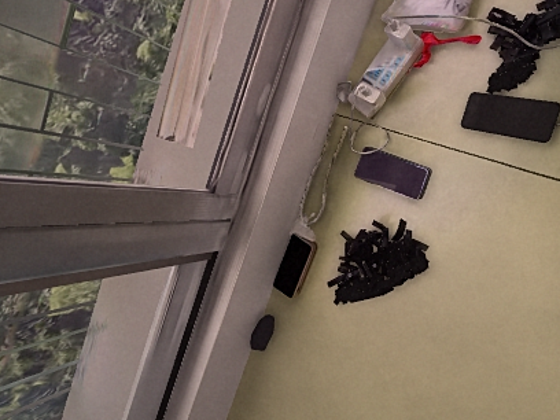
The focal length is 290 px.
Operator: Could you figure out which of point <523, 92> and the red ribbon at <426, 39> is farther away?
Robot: the red ribbon at <426, 39>
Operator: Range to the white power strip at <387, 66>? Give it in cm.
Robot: 54.9 cm
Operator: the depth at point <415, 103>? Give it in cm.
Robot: 53.7 cm
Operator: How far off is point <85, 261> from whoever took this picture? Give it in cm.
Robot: 52.4 cm
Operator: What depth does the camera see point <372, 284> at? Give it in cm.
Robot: 60.3 cm
